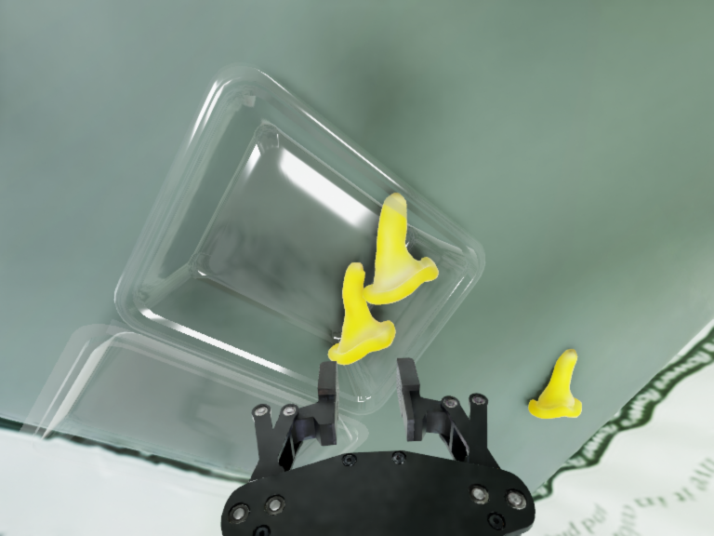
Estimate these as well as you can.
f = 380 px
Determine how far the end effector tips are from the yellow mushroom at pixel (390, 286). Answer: 2.5 inches, roughly.
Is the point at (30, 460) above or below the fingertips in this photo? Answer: In the photo, the point at (30, 460) is below the fingertips.
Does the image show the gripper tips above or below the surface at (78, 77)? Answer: The gripper tips appear below the surface at (78, 77) in the image.
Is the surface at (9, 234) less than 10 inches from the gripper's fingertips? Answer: Yes
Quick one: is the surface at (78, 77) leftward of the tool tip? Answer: Yes
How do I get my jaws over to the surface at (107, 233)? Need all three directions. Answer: 5.2 inches to the left, 2.2 inches up and 1.9 inches forward in the hand's frame.
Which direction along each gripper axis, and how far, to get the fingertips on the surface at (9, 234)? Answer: Measured from the fingertips in the gripper's own frame, the surface at (9, 234) lies 6.8 inches to the left, 2.3 inches up and 1.6 inches forward.
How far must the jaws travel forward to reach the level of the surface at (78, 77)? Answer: Estimated 1.9 inches.
